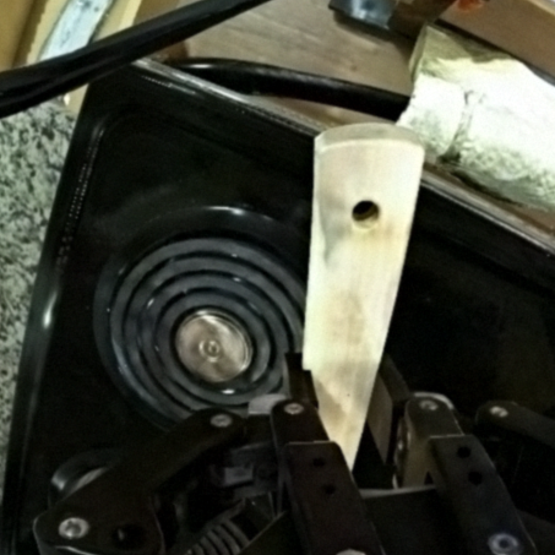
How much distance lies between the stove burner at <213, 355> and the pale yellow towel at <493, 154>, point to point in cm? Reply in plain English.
Best guess: 24.4 cm.

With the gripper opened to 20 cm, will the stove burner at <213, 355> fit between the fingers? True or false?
true

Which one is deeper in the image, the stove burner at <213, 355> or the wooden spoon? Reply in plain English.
The farther one is the stove burner.

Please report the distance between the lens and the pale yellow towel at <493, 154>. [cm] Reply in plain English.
Its depth is about 33.0 cm.

